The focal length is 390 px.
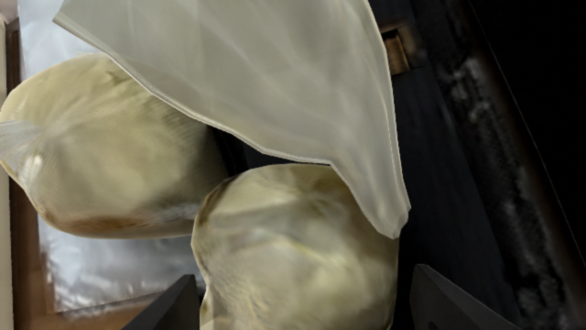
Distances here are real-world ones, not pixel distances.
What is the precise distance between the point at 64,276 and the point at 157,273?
4.7 cm

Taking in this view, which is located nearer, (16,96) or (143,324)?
(143,324)

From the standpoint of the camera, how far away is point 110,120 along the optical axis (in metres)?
0.123

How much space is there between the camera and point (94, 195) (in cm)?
11.7

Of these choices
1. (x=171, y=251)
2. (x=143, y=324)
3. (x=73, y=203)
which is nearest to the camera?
(x=143, y=324)

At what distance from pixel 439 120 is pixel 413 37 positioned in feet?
0.115

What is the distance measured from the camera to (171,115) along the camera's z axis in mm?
135

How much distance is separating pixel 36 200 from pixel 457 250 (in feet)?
0.458

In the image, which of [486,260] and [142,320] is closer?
[142,320]

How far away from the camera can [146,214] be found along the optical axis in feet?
0.403

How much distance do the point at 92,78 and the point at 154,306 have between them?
8.4cm

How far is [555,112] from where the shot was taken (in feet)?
0.344

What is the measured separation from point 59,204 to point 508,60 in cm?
14.6

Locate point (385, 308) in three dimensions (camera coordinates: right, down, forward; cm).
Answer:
(1.9, 2.9, 7.7)

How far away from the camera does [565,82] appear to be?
9.6 cm

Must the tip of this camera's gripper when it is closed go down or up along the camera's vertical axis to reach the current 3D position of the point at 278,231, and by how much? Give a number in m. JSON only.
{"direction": "up", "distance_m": 0.018}

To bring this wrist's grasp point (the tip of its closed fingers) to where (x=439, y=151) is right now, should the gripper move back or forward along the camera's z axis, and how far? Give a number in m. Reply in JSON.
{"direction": "forward", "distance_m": 0.033}

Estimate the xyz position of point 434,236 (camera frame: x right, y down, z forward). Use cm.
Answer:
(5.1, 2.6, 13.9)

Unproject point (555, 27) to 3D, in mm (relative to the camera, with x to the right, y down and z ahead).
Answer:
(64, -33, 93)

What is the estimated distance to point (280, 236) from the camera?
0.306 ft

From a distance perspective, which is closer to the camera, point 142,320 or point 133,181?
point 142,320

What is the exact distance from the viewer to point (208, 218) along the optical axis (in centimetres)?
11.1

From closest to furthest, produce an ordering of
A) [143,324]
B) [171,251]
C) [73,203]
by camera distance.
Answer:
[143,324] < [73,203] < [171,251]

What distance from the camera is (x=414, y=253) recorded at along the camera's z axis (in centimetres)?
14.0

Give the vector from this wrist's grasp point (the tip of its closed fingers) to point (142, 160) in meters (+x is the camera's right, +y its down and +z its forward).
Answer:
(-0.051, -0.036, 0.013)

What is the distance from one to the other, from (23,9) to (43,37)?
0.022 metres

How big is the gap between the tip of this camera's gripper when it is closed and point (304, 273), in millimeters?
28
